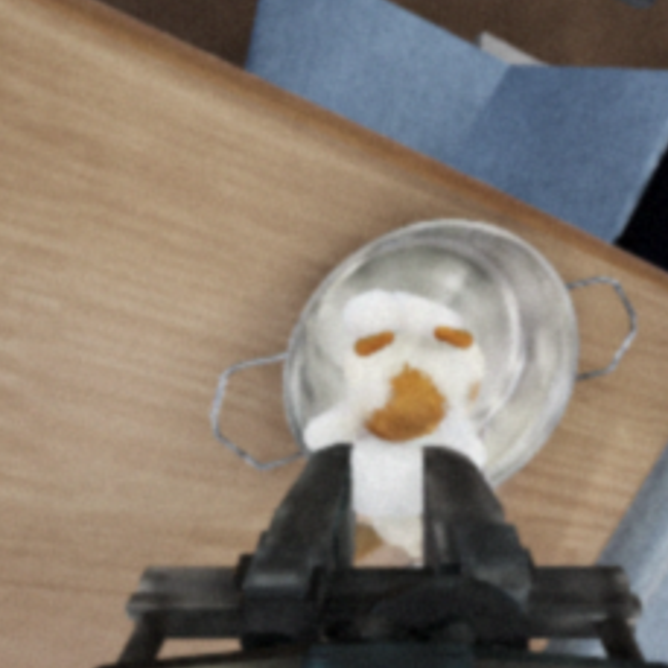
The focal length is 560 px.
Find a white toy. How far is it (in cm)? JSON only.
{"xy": [392, 395], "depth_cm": 13.1}
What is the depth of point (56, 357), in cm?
17.6
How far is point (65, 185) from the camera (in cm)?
15.8
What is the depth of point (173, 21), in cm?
68.3
